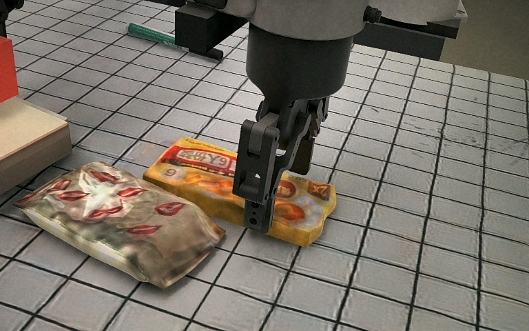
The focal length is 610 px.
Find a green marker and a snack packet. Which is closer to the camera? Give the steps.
Green marker: pixel (156, 37), depth ≈ 79.0 cm
Snack packet: pixel (105, 197), depth ≈ 46.9 cm
Compare the depths: 46.9 < 79.0
Closer to the camera: snack packet
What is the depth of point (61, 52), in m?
0.743
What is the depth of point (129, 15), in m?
0.870
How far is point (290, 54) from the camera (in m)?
0.407
